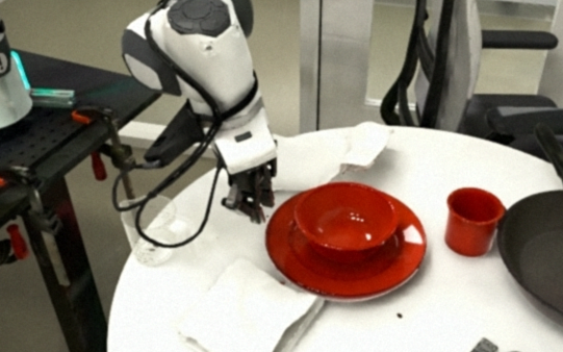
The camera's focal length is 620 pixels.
1. Along the viewing direction, how far away is the red mug @ [480, 210]? Use a full sentence.
Relative to the camera, the red mug @ [480, 210] sits at a depth of 104.1 centimetres.
2. Along the viewing direction, how far away is the office chair @ [457, 14]? Use a full sentence.
Relative to the camera, the office chair @ [457, 14] sits at a depth of 134.8 centimetres.
3. Along the viewing direction, how far away is the point at [459, 0]? Use a full sentence.
Relative to the camera, the point at [459, 0] sits at a depth of 132.2 centimetres.
